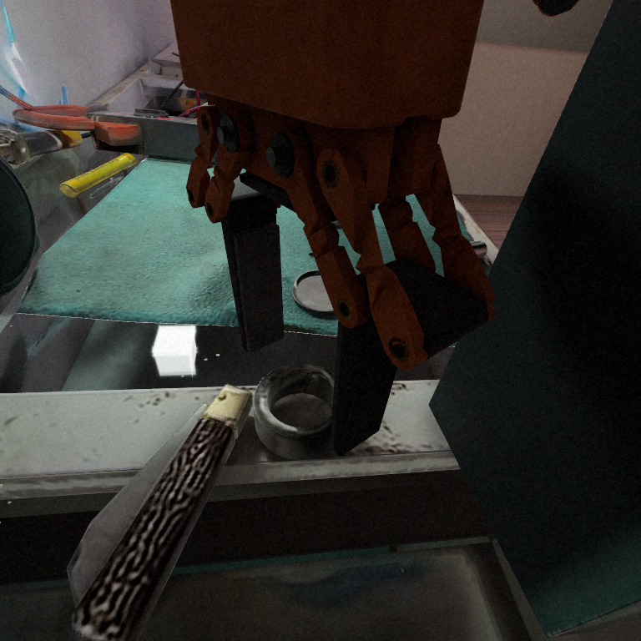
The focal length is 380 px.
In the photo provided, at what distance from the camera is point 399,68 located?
0.07 metres

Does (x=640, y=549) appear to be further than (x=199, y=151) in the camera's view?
No

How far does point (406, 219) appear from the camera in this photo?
10.7 cm

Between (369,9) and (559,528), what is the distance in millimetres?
146

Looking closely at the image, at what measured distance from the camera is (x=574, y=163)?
0.342 ft

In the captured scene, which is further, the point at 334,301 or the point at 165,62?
the point at 165,62

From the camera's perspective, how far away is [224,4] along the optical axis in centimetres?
8.5

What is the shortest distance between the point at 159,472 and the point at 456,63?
16.5 centimetres

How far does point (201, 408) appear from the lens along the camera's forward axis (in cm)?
17.6

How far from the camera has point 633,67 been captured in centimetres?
8.8

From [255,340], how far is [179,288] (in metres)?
0.09

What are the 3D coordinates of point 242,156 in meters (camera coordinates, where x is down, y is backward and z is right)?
(-0.050, -0.117, -0.024)

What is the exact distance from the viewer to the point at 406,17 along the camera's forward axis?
6.5 cm

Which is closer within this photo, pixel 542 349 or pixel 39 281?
pixel 542 349

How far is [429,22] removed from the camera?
0.225ft

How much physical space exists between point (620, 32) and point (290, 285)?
19.8 cm

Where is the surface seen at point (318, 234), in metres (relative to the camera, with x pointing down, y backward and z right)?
(-0.022, -0.095, -0.001)
